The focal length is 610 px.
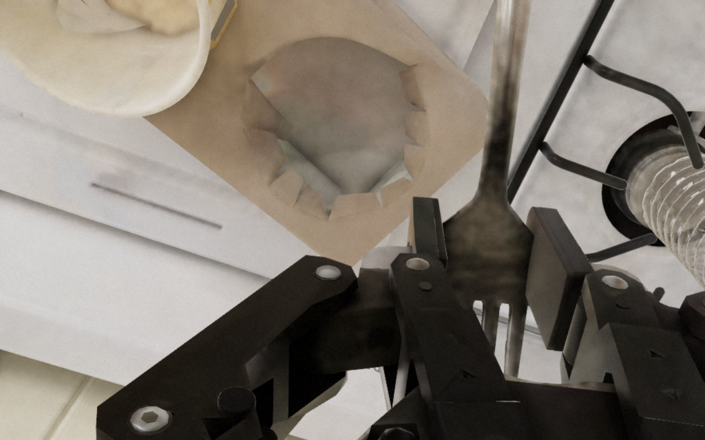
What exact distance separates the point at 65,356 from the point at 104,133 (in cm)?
13.4

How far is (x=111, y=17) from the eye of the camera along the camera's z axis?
0.898 ft

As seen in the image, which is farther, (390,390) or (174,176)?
(174,176)

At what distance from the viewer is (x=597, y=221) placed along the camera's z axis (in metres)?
0.440

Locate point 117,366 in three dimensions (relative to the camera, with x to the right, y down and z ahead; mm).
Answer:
(-140, 87, 362)

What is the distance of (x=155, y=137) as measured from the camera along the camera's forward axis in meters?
0.363

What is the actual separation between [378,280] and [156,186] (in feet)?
0.918

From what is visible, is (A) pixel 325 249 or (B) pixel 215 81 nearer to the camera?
(B) pixel 215 81

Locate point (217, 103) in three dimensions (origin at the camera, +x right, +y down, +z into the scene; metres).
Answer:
(-0.061, -0.053, 0.274)

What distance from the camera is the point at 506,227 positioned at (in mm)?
160

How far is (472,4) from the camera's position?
1.053ft

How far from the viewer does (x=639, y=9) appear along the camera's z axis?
37.9cm

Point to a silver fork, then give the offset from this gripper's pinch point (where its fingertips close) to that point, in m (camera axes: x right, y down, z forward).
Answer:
(471, 238), offset (-0.003, 0.001, -0.009)

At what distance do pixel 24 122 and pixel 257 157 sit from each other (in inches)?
6.90

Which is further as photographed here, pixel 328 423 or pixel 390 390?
pixel 328 423

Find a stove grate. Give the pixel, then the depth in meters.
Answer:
(686, 133), 0.356 meters

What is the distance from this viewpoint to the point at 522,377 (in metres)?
0.418

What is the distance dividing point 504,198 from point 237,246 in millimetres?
263

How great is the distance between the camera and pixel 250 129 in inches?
11.02
